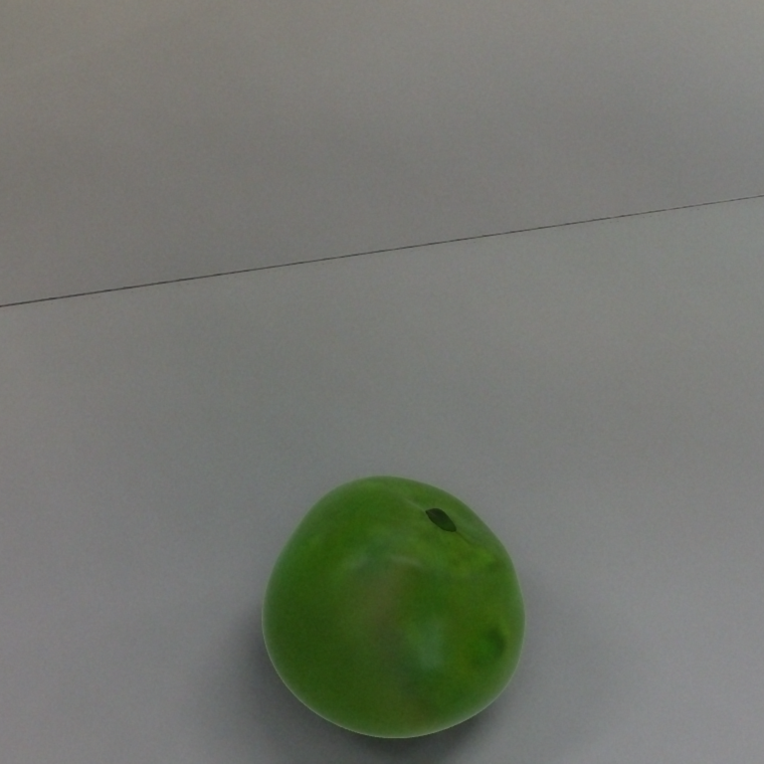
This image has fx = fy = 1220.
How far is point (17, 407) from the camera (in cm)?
51.1
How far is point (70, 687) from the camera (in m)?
0.418
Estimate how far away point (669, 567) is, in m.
0.451
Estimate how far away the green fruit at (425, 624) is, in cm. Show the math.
Real size ≈ 8.2 cm
Edges: (279, 552), (516, 670)
Size in pixels = √((516 - 279)² + (670 - 552)²) = 265 px
Distance from the camera = focal length × real size / size in pixels = 1220 × 8.2 / 265 = 37.8 cm
